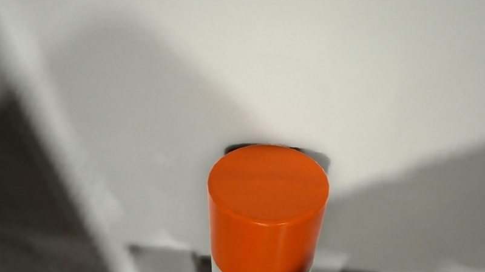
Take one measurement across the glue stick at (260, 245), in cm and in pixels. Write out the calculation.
Physical size ≈ 2.4 cm
Edges: (210, 245), (317, 245)
Size in the image = 317 − 210 = 107 px
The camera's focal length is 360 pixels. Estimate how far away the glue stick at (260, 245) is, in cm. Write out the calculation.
Distance from the camera = focal length × physical size / size in the image = 360 × 2.4 / 107 = 8.1 cm
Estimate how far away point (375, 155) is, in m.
0.085
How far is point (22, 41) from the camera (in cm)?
7.9
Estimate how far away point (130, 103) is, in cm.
8.5
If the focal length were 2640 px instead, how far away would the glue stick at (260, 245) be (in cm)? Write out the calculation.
Distance from the camera = focal length × physical size / size in the image = 2640 × 2.4 / 107 = 59.2 cm
